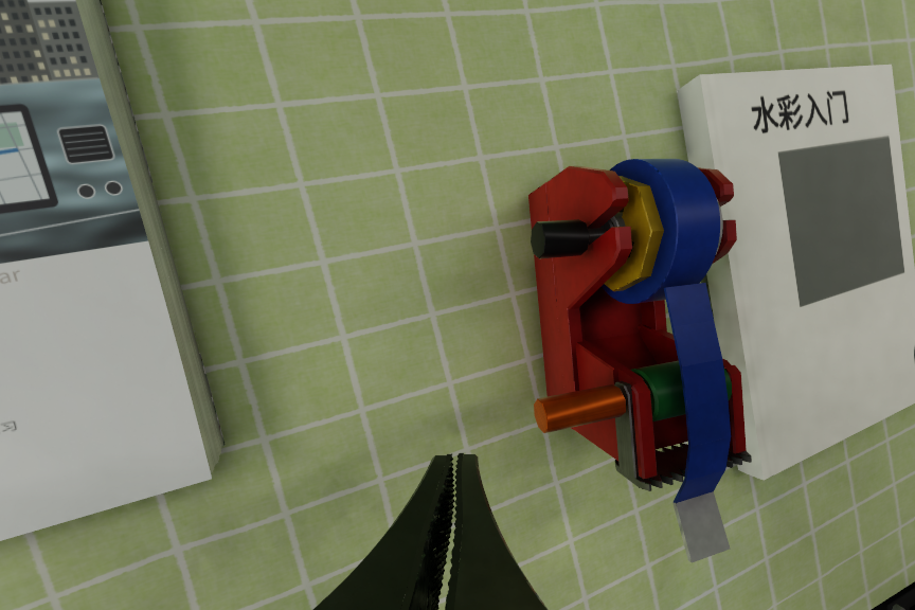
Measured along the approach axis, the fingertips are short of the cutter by 1.0in.
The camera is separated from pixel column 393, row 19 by 7.5in.
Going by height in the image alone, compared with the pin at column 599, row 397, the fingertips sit lower.
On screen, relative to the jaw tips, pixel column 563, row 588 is lower.
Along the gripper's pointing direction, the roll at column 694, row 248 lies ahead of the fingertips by 1.3in.
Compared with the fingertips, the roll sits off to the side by 3.5in right.
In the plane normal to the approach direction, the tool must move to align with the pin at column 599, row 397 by 2.1in right and 0.7in up.
